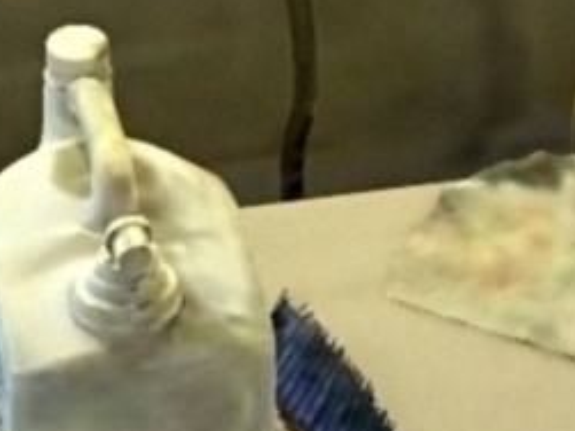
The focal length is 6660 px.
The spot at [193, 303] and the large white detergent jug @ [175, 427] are 7 centimetres apart.
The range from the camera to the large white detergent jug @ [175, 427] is 387 centimetres.
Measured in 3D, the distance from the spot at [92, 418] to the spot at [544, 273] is 43 centimetres.
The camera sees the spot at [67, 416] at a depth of 385 centimetres.
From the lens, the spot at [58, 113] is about 396 centimetres away.
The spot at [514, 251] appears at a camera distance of 419 centimetres.
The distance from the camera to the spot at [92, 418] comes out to 385 centimetres.
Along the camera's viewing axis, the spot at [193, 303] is 386 centimetres out.
